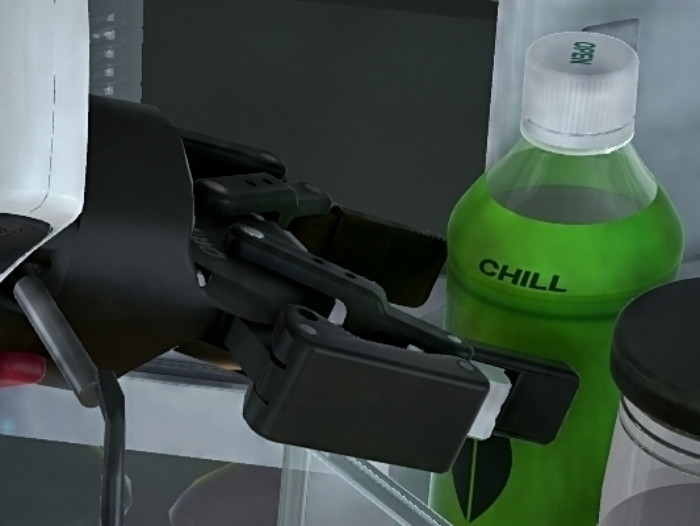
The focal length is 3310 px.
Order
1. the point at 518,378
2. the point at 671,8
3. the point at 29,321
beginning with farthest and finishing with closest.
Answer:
the point at 671,8 > the point at 518,378 > the point at 29,321

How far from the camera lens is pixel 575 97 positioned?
0.871m

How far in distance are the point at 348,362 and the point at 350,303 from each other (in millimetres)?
41

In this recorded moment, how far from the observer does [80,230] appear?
791 millimetres

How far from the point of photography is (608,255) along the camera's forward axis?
879mm

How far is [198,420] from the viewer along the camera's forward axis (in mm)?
1397

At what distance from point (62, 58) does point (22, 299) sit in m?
0.070

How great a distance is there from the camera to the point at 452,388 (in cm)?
81.4

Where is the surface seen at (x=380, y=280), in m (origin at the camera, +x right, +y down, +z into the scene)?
(0.008, 0.005, 0.926)

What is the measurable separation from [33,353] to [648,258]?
17.7cm

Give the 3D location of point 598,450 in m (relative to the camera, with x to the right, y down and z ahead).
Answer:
(0.068, 0.051, 0.903)

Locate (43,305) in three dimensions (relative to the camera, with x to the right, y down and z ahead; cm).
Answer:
(-7.2, 1.0, 77.5)

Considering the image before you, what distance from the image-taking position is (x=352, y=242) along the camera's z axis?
91.6cm

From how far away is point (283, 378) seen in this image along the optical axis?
31.26 inches

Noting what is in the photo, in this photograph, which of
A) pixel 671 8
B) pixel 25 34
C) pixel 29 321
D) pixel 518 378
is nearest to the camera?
pixel 25 34

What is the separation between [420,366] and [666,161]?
0.702ft

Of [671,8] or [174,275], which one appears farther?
[671,8]

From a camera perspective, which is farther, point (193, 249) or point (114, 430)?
point (193, 249)

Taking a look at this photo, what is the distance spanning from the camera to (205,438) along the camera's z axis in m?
1.401

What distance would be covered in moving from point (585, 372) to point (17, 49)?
8.69 inches

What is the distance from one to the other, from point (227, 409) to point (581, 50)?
536 mm

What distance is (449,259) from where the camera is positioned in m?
0.903

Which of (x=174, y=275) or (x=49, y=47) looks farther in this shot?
(x=174, y=275)
